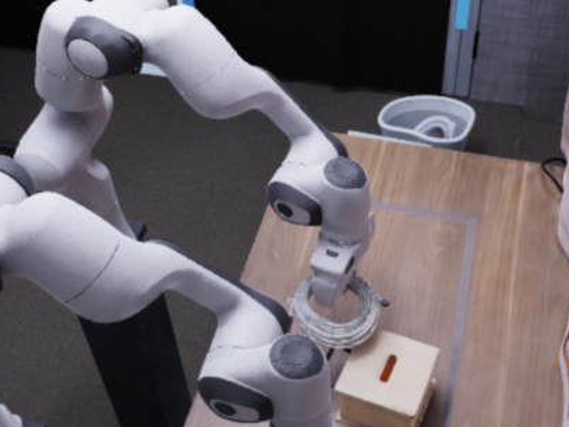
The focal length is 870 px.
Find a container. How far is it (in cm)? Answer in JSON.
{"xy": [416, 123], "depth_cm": 316.1}
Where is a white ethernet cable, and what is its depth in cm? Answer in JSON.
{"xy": [364, 289], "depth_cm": 160.3}
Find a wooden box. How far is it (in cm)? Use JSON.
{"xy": [361, 384], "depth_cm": 152.2}
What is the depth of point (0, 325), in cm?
277.2
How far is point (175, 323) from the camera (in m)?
2.791
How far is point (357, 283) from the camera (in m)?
1.608
